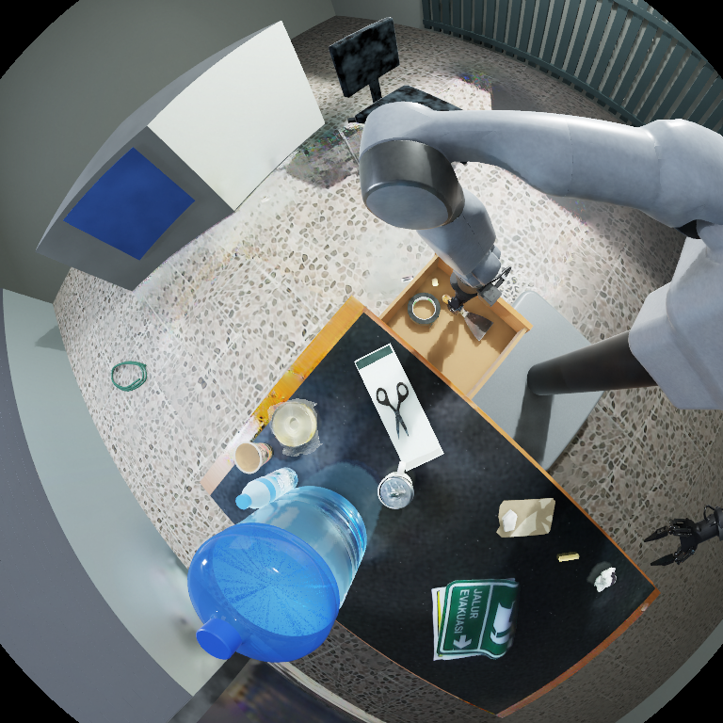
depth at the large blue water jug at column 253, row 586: 13.6 inches.
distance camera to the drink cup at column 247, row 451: 27.6 inches.
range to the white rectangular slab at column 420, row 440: 28.5 inches.
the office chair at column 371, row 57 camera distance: 36.5 inches.
